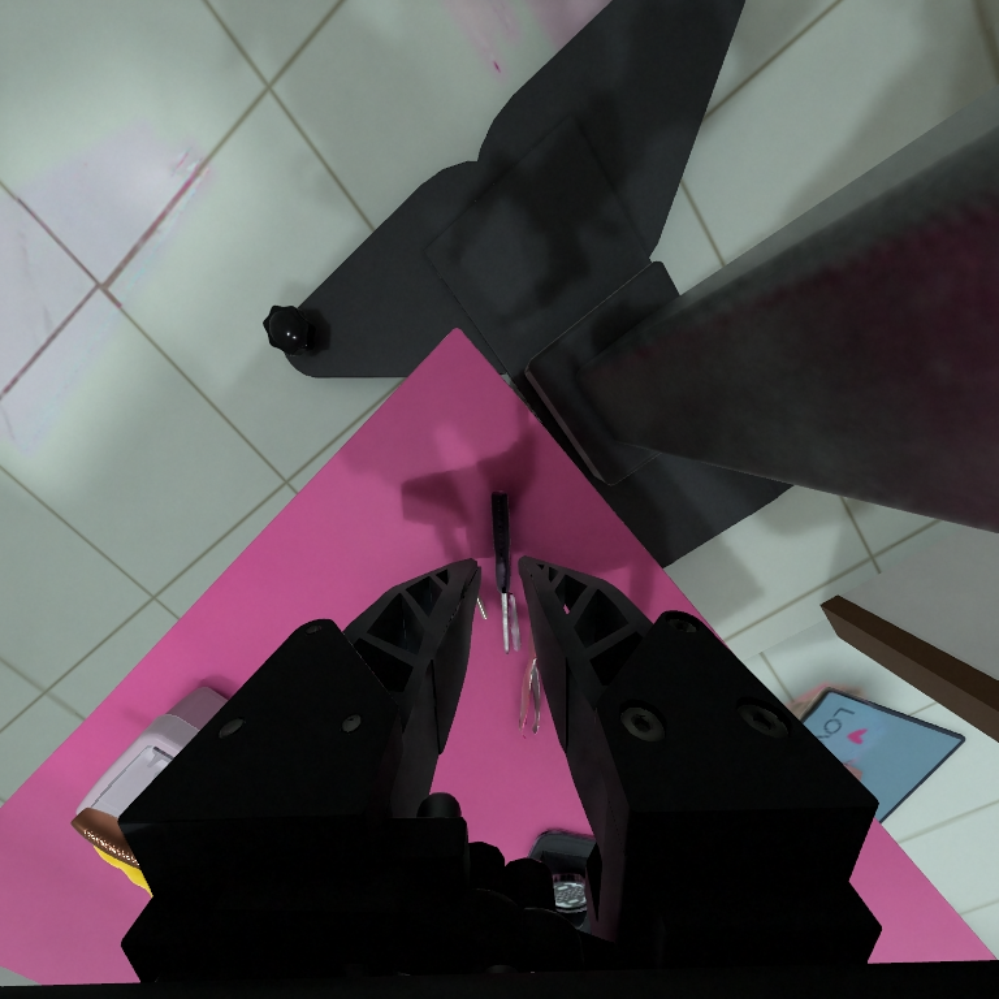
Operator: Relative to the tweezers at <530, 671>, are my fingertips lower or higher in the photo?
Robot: The fingertips are higher in the photo.
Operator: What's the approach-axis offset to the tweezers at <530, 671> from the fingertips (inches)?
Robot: For the fingertips to be even with the tweezers at <530, 671>, the arm must advance 0.6 inches.
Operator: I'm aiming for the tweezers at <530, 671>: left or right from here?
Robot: With respect to the fingers, the tweezers at <530, 671> is located on the right.
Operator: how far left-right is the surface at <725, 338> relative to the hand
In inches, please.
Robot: The left/right gap between the gripper fingers and the surface at <725, 338> measures 4.2 inches right.
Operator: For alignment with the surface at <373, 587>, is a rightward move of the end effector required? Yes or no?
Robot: no
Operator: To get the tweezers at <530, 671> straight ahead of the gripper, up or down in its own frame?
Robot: For pointing at the tweezers at <530, 671>, the required vertical shift in the end effector's frame is down.
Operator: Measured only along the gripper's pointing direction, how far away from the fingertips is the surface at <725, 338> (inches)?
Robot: The along-axis distance from the fingertips to the surface at <725, 338> works out to 2.1 inches.
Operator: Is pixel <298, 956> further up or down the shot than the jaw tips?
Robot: Pixel <298, 956> is further down in the shot.
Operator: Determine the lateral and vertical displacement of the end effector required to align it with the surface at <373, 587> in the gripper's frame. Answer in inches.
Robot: To line the gripper up with the surface at <373, 587> in its own frame, it should move 2.4 inches left and 0.8 inches down.
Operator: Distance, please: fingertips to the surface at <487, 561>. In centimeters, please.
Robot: The gap between the jaw tips and the surface at <487, 561> is about 2.3 centimeters.
